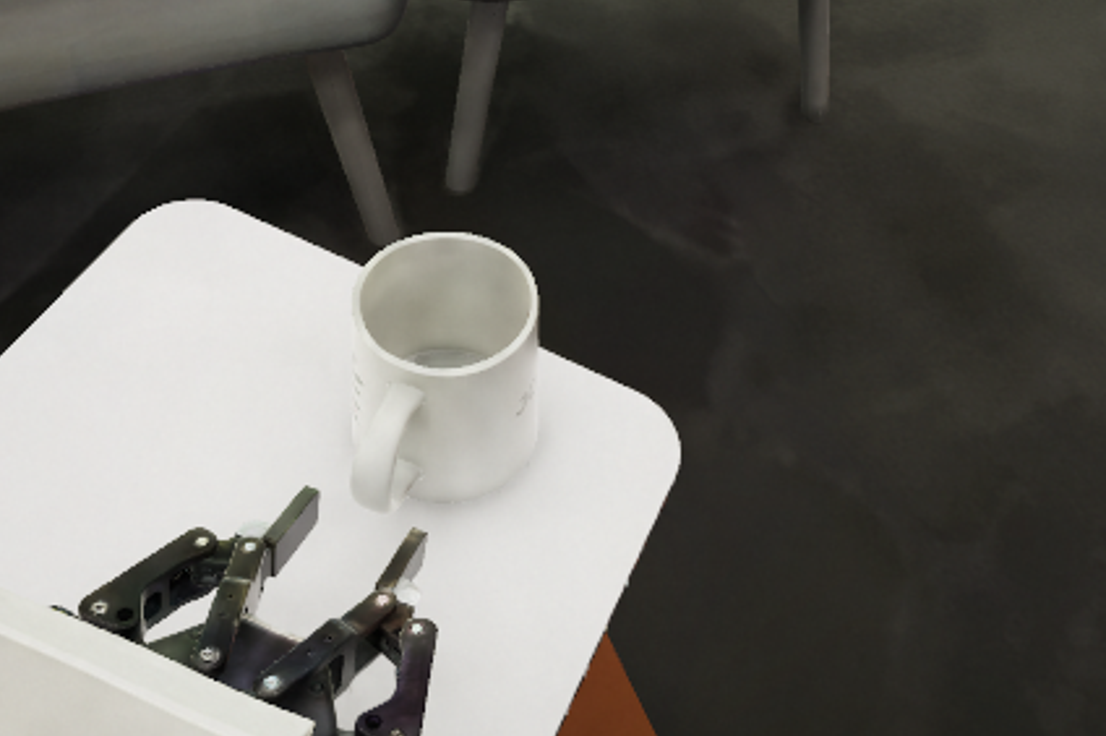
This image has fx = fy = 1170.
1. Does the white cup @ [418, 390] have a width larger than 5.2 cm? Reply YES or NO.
YES
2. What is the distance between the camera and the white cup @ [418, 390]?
53.1 cm
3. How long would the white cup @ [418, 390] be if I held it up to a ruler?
13.7 cm
